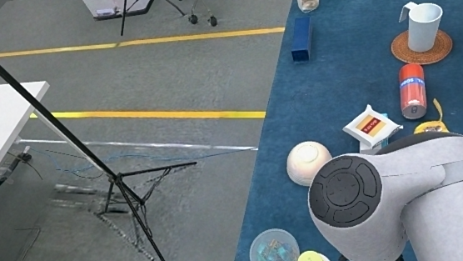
Taking its longest dimension, the orange drink can @ column 415, row 79 measures about 5.8 inches.
From the viewpoint of this photo, the white cup @ column 427, row 20 is 39.0 inches away.
The real-world distance between the white cup @ column 427, row 20 and the orange drink can @ column 415, row 79 is approximately 9.0 inches.
